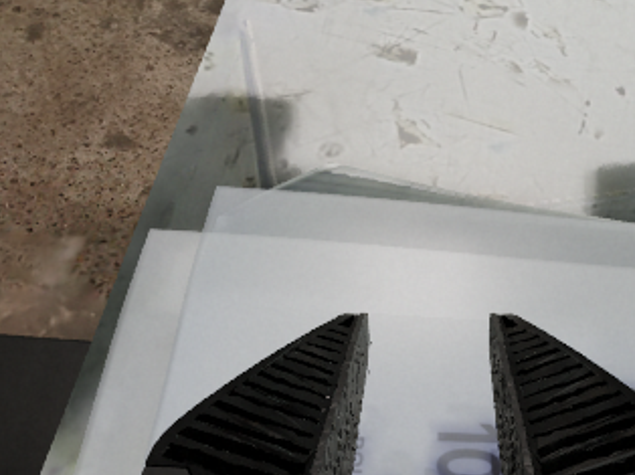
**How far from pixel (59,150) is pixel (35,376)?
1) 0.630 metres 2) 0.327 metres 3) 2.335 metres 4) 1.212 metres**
1) 0.630 metres

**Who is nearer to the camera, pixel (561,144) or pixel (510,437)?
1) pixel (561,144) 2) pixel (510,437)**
2) pixel (510,437)

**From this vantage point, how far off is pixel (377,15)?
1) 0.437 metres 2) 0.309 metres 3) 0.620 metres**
1) 0.437 metres

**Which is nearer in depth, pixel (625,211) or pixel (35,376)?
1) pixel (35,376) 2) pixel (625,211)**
2) pixel (625,211)

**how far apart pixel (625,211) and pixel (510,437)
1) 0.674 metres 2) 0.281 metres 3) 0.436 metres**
2) 0.281 metres

